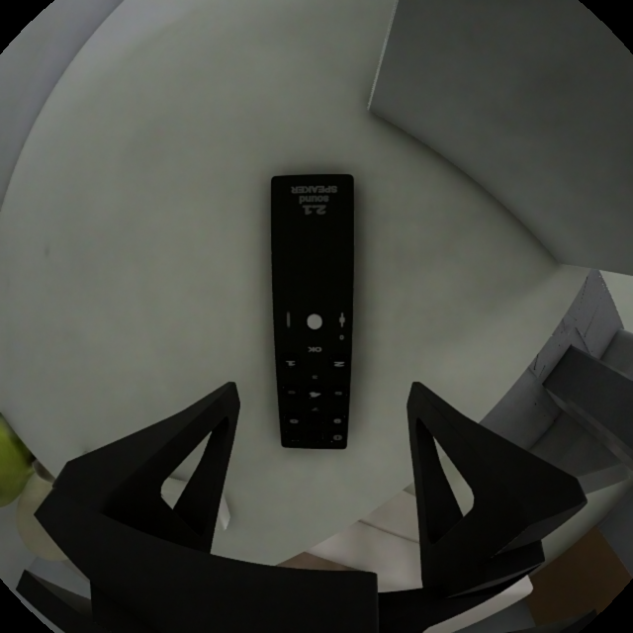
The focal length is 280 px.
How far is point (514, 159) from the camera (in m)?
0.088
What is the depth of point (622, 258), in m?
0.076
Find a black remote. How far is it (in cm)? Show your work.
Location: (308, 393)
Edge pixels: (273, 312), (353, 312)
Span in the image = 353 - 273 = 80 px
Real span ≈ 3.9 cm
Depth = focal length × real span / span in the image = 280 × 3.9 / 80 = 13.7 cm
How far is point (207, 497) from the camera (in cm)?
8.2
